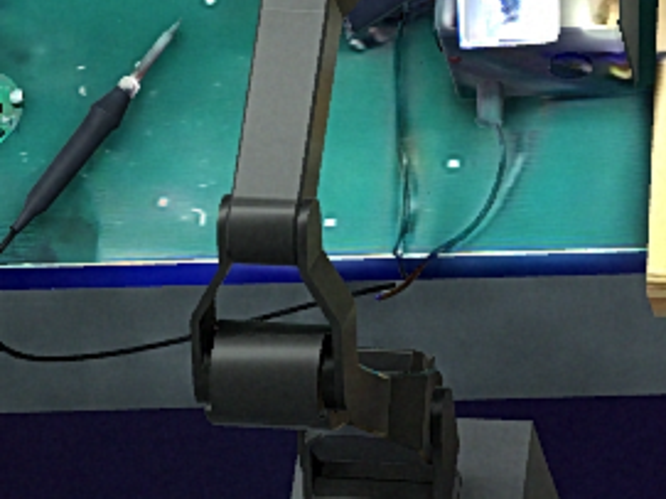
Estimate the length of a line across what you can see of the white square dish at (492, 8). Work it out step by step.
Real size: about 6.1 cm
Edges: (457, 3), (557, 3)
Size in pixels = 557 - 457 = 100 px
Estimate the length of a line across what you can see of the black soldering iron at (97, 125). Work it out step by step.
Real size: about 15.0 cm
Edges: (26, 225), (165, 32)
Size in pixels = sqrt((165 - 26)^2 + (225 - 32)^2) = 238 px
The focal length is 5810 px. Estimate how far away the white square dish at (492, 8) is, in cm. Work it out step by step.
Depth = focal length * real size / size in pixels = 5810 * 6.1 / 100 = 354.4 cm
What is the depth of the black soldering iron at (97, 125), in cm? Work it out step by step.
Depth = focal length * real size / size in pixels = 5810 * 15.0 / 238 = 366.2 cm
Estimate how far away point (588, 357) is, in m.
4.31
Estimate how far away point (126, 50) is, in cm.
364.0
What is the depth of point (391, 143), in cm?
358.6
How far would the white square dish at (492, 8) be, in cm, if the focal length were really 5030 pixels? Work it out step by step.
Depth = focal length * real size / size in pixels = 5030 * 6.1 / 100 = 306.8 cm
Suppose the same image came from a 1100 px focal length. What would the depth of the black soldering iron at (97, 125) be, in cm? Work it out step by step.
Depth = focal length * real size / size in pixels = 1100 * 15.0 / 238 = 69.3 cm
